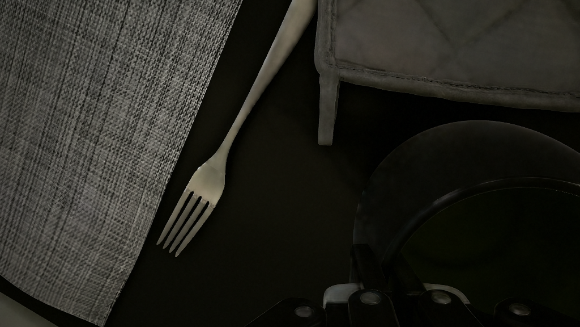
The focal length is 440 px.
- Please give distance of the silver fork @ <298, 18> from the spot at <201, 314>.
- 21.0 cm
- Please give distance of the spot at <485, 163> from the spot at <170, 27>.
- 20.4 cm
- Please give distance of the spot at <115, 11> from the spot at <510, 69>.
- 23.1 cm
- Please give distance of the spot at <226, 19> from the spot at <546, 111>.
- 18.6 cm
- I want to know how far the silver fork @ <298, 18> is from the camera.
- 25.0 cm
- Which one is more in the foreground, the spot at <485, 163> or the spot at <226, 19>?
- the spot at <485, 163>
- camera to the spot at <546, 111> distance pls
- 23.9 cm
